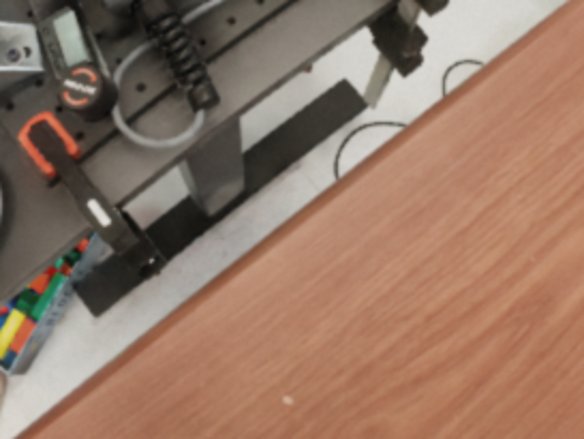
The distance between the lens and the spot at [292, 150] is 109.4 cm.
Judging by eye, the spot at [31, 1] is 40.8 cm from the camera.
In terms of distance to the camera, between the spot at [191, 91] and the spot at [214, 157] the larger belongs to the spot at [214, 157].
The camera sees the spot at [103, 103] at a depth of 38.2 cm.
The spot at [103, 103] and the spot at [65, 22] are 6.9 cm apart.
The camera's distance to the spot at [65, 22] comes out to 39.3 cm.
A straight line from the spot at [31, 1] to the spot at [292, 150] would be 71.1 cm long.
In the real scene, the spot at [191, 91] and the spot at [214, 157] are separated by 40.4 cm, point to point.
